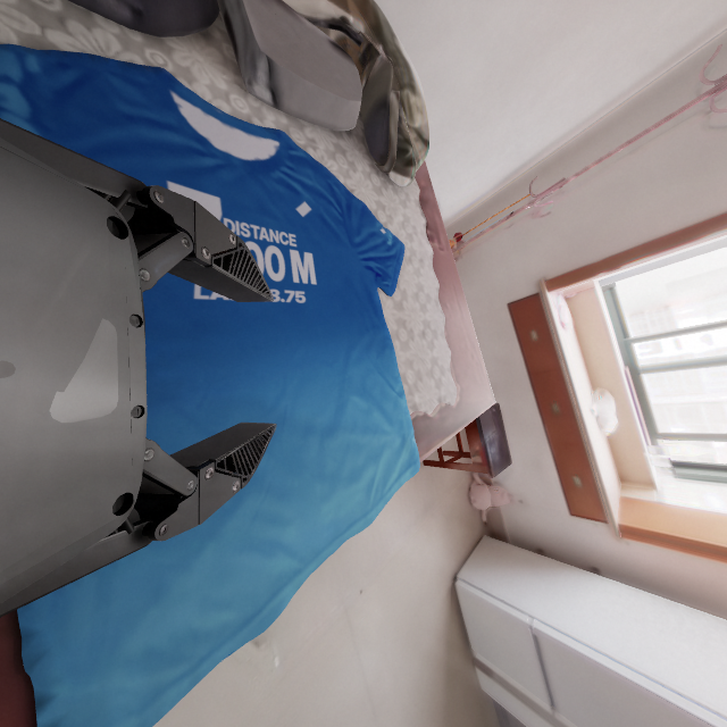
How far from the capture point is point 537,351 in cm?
155.8

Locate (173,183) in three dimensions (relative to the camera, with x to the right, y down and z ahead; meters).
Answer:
(-0.246, -0.233, 0.314)

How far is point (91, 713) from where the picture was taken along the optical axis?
0.201 m

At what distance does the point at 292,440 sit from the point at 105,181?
318mm

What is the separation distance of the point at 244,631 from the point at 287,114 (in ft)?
2.603

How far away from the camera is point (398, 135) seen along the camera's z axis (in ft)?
1.880

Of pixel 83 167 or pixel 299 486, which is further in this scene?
pixel 299 486

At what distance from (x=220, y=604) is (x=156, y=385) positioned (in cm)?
24.9

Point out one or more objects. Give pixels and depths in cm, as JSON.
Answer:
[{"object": "wooden window sill drawers", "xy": [533, 331], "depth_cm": 154.1}, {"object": "dark wooden stool", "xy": [482, 456], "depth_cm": 136.8}]

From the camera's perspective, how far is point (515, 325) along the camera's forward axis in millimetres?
1622

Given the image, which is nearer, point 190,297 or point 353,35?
point 190,297

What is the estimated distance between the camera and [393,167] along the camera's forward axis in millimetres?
588

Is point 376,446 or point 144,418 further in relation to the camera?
point 376,446

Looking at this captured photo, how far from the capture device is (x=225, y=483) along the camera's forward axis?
0.119 m

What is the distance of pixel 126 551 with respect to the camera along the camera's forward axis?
0.080 m

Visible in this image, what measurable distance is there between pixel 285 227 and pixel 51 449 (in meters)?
0.439

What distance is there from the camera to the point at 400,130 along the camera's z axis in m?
0.573

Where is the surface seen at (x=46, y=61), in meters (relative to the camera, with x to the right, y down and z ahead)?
(-0.341, -0.324, 0.261)
